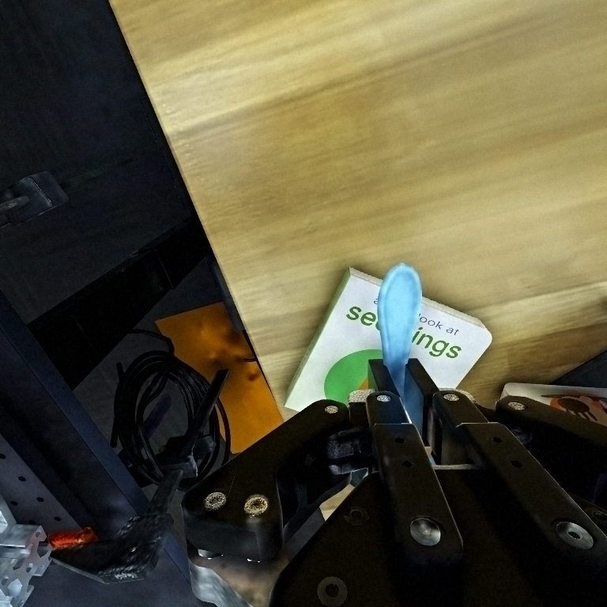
[request] What's the difference between how far the light blue spoon at pixel 397,333 is and how far the spot at pixel 499,483 is from the camera? (Unit: inches) No need to be exact. Answer in JSON.
[reply] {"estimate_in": 3}
[request] What's the difference between how far the spot at pixel 499,235 is and how far the spot at pixel 540,524 is from the camera? (Unit: inches) No need to be exact. Answer in JSON.
[reply] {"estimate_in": 5}
[request] What's the difference between how far the spot at pixel 603,7 is and how far the spot at pixel 501,439 is from the camera? (Unit: inches) No need to be exact. Answer in JSON.
[reply] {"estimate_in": 2}
[request] Depth estimate for the spot at pixel 489,360, please. (Unit: inches) No need to be exact. Answer in JSON.
[reply] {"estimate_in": 9}
